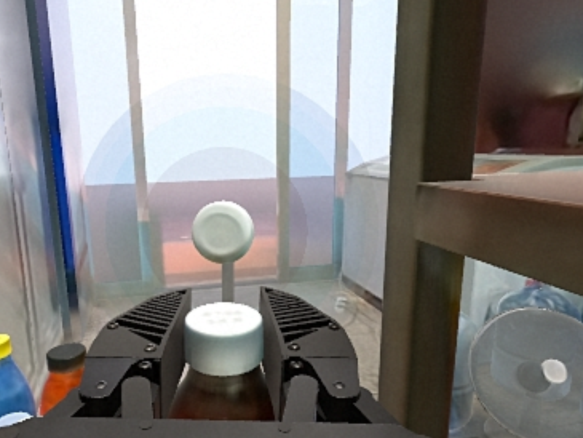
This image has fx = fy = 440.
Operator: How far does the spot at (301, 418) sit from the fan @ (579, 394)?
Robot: 154.2cm
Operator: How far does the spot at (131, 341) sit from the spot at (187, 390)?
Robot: 4.3cm
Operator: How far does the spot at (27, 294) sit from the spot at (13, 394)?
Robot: 111.0cm
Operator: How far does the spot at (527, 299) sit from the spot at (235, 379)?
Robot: 184.2cm
